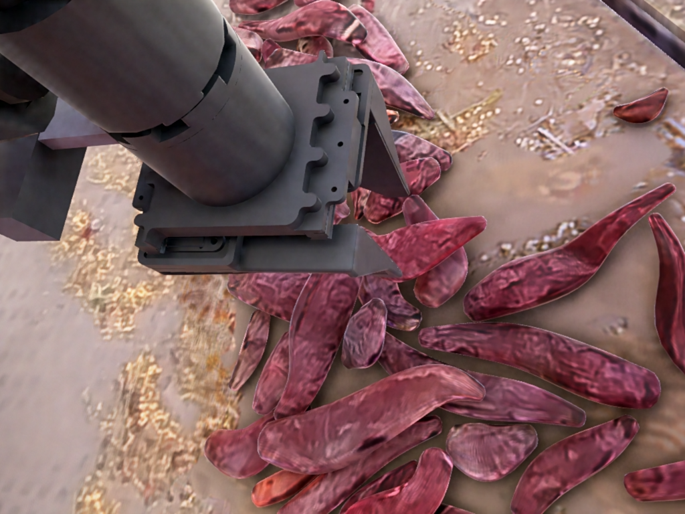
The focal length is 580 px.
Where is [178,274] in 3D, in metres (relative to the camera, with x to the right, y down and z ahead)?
(-0.077, 0.008, 0.269)

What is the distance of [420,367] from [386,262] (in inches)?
2.76

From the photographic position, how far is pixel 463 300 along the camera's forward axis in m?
0.337

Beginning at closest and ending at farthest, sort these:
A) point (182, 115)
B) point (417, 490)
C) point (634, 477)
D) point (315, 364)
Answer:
point (182, 115) < point (634, 477) < point (417, 490) < point (315, 364)

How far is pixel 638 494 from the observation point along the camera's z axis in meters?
0.262

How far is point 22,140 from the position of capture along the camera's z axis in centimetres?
24.0

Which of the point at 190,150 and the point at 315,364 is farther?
the point at 315,364

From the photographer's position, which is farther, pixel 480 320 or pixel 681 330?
pixel 480 320

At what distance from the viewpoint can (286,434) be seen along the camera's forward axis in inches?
13.41

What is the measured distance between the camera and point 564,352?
0.294 metres

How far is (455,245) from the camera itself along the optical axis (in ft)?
1.063

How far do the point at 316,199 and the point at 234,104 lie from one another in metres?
0.047

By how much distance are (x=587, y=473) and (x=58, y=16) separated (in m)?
0.279

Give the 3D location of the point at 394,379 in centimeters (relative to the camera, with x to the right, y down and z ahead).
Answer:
(2.9, 6.8, 31.9)

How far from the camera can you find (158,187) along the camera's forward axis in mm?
248

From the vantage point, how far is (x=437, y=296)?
0.339 m
